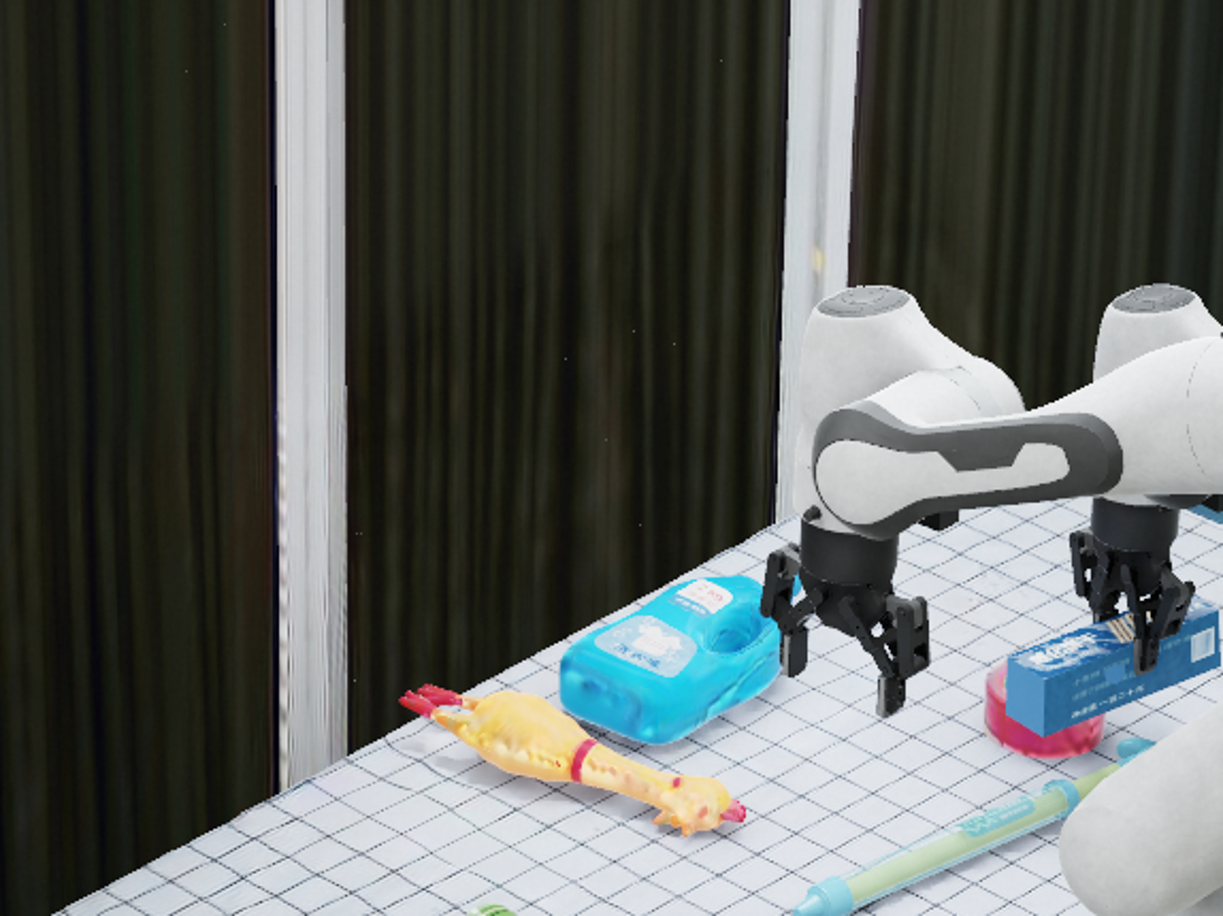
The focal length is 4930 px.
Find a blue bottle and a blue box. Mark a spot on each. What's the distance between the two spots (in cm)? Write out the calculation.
Blue bottle: pixel (693, 680), depth ~ 431.1 cm
Blue box: pixel (1098, 676), depth ~ 421.3 cm
Offset in the image plane ~ 34.3 cm
Depth offset = 431.1 - 421.3 = 9.8 cm
Straight-line distance = sqrt(offset in the image plane**2 + depth offset**2) = sqrt(34.3**2 + 9.8**2) = 35.7 cm
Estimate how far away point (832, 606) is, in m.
3.755
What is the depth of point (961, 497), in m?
3.494
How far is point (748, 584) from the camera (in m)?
4.451
